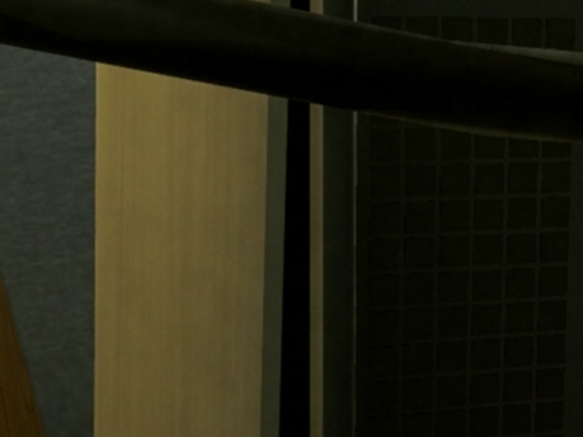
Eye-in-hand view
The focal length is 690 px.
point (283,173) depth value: 0.366 metres
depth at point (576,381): 0.389 metres
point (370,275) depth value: 0.358 metres
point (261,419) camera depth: 0.470 metres
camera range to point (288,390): 0.380 metres
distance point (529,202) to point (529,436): 0.129 metres
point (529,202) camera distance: 0.364 metres
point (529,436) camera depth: 0.391 metres
